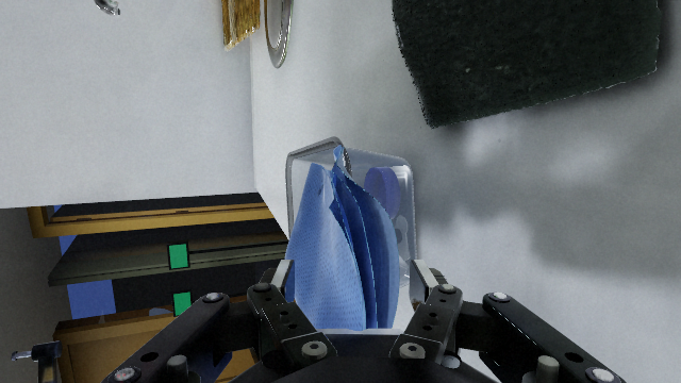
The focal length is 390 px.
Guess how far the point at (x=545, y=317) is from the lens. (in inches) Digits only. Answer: 6.5
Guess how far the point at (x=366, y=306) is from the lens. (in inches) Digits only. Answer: 8.1
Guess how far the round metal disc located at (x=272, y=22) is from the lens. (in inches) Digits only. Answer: 24.2
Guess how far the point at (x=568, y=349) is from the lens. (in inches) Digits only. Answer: 4.5
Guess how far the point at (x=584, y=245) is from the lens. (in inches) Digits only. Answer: 5.8
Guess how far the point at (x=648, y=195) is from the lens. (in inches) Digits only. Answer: 4.9
